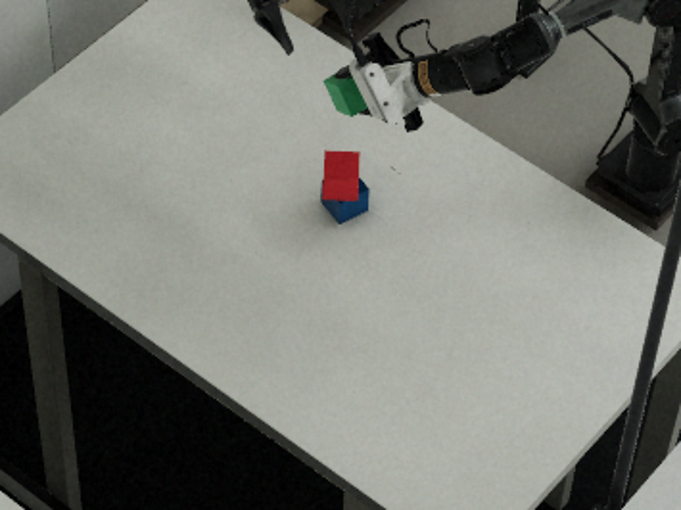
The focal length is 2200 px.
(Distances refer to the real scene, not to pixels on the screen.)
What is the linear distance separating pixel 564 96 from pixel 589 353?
0.517m

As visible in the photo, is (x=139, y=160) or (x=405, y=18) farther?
(x=405, y=18)

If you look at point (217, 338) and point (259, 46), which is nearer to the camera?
point (217, 338)

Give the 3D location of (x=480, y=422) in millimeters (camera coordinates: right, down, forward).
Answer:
(188, 225, 2960)

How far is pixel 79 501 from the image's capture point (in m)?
3.673

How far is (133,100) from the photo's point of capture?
3.298 meters

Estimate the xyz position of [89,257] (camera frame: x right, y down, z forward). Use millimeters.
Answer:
(-353, 4, 3111)

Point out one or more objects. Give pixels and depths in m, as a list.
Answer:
- red cube (344, 171): 3.094 m

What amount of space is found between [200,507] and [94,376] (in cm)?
32.7

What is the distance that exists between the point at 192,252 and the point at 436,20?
62.5 centimetres

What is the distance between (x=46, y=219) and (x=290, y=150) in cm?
37.1

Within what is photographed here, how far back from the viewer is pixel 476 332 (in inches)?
120.16

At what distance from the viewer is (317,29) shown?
11.340 feet

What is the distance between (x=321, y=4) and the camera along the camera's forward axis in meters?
3.466

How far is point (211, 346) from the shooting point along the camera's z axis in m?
3.024

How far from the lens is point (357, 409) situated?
9.734ft

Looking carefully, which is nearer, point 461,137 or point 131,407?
point 461,137

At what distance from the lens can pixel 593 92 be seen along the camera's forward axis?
11.132 ft
